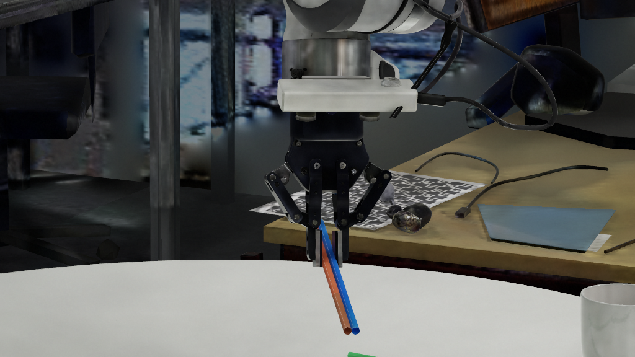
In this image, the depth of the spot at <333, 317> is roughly 2.91 m.
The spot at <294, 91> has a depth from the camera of 2.38 m.
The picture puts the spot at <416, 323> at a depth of 2.89 m.
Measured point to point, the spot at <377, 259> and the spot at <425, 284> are 0.26 m apart.
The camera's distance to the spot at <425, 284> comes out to 3.07 m.
